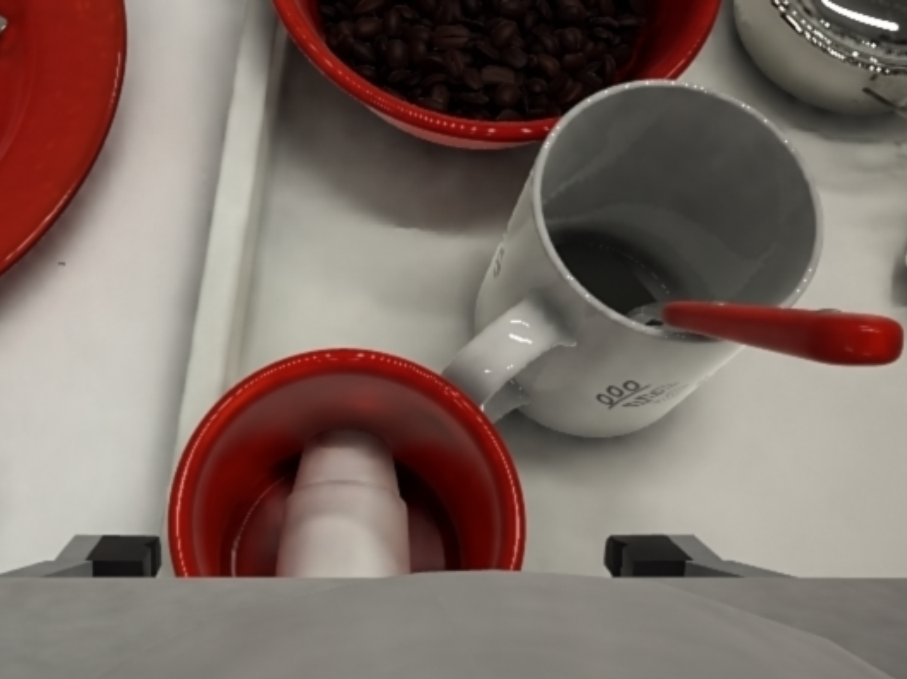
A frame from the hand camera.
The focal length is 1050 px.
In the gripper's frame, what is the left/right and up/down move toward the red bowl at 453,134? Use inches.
1.2 in to the right / 3.5 in up
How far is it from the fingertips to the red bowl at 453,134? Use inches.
roughly 7.5 in
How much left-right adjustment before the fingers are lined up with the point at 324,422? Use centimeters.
1.1 cm to the left
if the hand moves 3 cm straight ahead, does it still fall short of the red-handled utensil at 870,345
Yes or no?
no
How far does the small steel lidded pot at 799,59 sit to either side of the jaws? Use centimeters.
16.7 cm to the right
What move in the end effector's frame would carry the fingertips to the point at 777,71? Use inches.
6.5 in to the right / 4.7 in up / 9.4 in forward
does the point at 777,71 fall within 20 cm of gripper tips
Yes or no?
no
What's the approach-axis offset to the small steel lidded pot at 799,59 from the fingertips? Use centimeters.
roughly 22.7 cm
